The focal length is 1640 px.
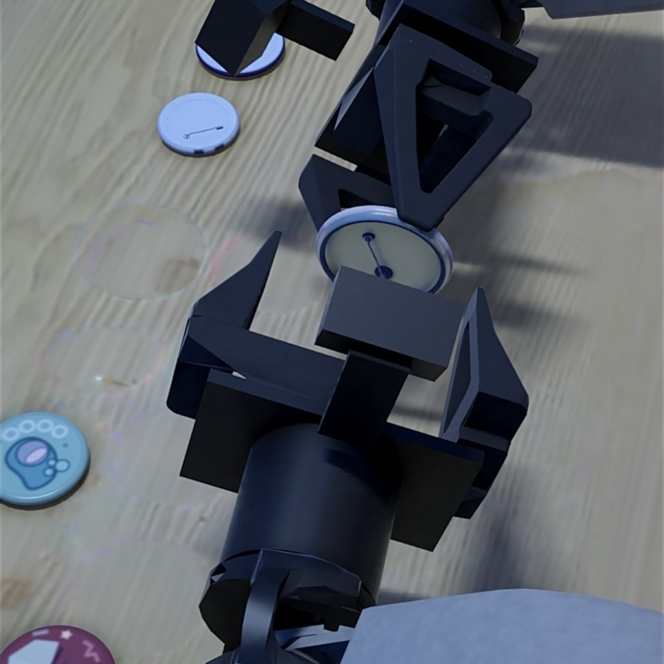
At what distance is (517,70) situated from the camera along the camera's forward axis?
71.4 centimetres

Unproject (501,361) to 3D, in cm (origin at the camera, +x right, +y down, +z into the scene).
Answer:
(6.4, 1.1, 61.6)

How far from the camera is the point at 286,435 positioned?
0.582m

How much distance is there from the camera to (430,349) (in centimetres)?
52.3

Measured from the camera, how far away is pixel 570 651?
0.450 metres

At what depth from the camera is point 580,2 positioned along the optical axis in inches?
30.60

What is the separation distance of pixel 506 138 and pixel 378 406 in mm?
188

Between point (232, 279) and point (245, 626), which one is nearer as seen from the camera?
point (245, 626)

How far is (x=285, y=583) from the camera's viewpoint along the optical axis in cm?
52.7

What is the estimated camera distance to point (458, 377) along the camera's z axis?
0.654 metres

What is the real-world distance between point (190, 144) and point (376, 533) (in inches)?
13.95

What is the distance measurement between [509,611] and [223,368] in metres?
0.171

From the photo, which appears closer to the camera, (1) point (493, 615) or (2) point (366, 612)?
(1) point (493, 615)

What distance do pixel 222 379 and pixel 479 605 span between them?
14.2 cm

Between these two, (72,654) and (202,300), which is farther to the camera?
(72,654)

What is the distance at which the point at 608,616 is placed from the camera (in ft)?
1.492

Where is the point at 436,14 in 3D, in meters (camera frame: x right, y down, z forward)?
(0.045, -0.136, 0.702)
